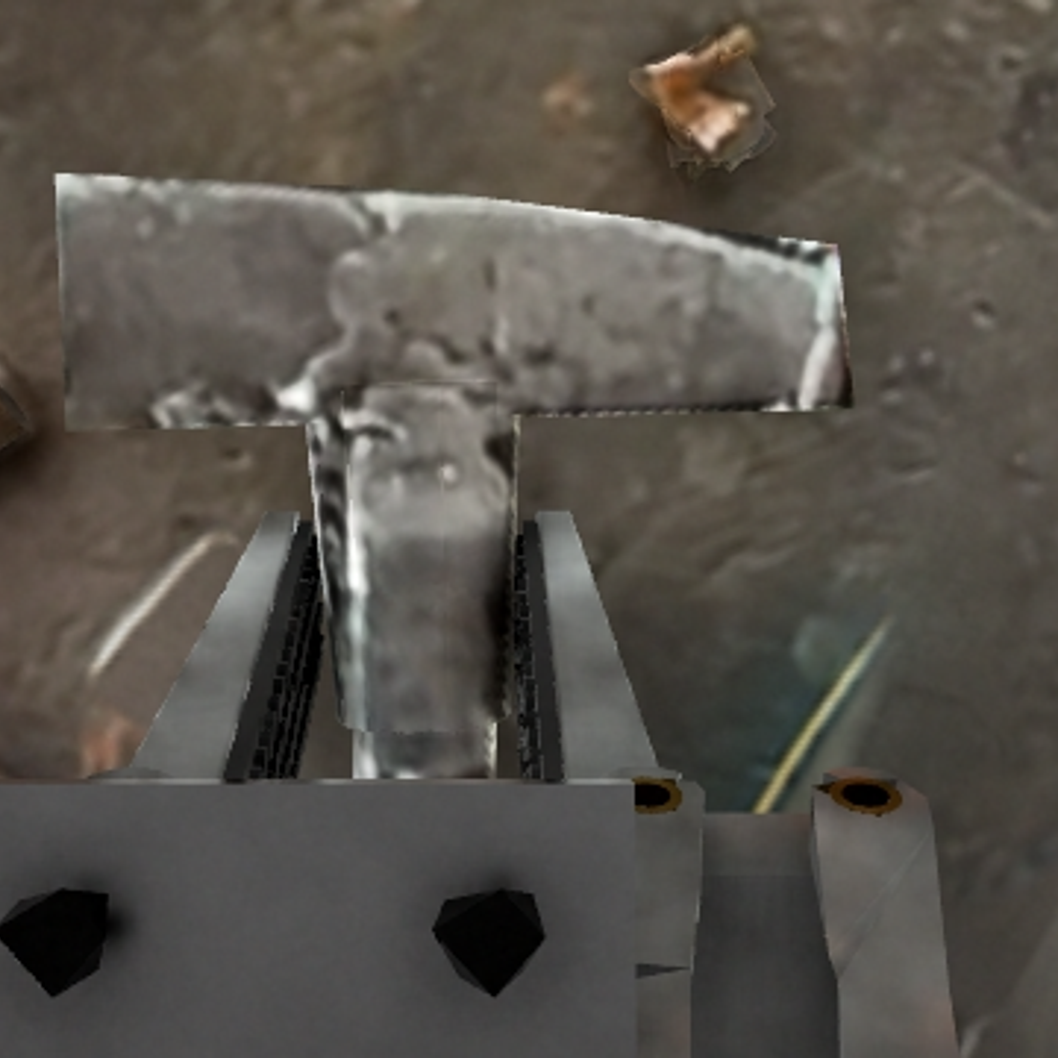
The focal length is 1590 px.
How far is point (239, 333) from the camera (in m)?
0.20
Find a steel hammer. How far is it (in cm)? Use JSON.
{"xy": [409, 415], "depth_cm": 19.4}
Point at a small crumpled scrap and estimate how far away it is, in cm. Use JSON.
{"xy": [700, 116], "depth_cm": 23.9}
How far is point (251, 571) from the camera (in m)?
0.19
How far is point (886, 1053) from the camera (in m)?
0.11
